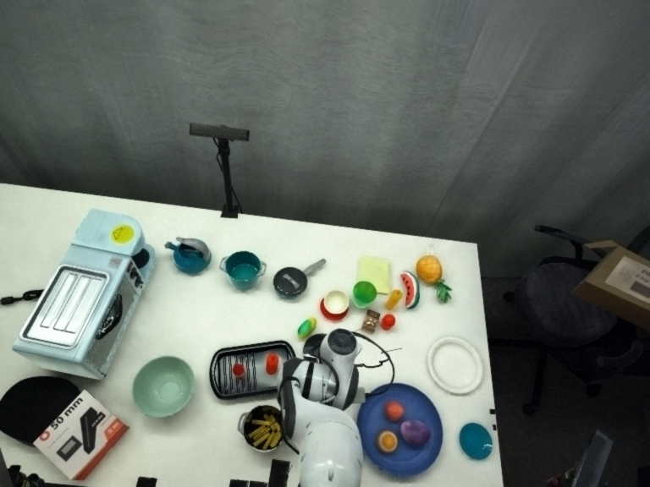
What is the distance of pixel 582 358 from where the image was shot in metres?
1.64

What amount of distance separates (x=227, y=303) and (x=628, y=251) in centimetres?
152.5

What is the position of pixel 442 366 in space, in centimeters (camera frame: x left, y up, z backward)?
(-37.4, -39.2, -138.4)

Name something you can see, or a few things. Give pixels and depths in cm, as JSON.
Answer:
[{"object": "product box", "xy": [75, 452], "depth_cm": 110.7}, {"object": "white plate", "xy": [454, 352], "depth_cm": 141.1}, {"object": "light blue toaster oven", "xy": [104, 231], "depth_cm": 128.2}, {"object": "green bowl", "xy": [159, 378], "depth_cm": 126.4}, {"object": "teal kettle", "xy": [190, 255], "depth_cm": 149.9}, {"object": "small teal toy plate", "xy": [478, 445], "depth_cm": 127.1}]

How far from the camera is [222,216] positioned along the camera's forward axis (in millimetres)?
1594

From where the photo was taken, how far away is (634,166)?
5.568 ft

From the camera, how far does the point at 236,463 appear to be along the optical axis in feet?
3.90

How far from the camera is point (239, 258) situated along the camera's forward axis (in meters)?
1.47

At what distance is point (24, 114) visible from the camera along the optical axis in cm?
155.9

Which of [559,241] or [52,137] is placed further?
[559,241]

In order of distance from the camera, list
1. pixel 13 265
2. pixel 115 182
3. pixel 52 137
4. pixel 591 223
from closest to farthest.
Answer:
pixel 13 265 → pixel 52 137 → pixel 115 182 → pixel 591 223

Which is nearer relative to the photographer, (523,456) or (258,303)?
(258,303)

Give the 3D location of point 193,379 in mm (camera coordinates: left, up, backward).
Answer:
(366, -378, -1208)

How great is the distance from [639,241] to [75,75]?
2192 millimetres

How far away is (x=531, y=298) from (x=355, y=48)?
110.5 centimetres

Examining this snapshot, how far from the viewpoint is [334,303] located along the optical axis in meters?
1.46

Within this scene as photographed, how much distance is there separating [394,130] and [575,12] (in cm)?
59.2

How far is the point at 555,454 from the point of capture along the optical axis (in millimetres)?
2015
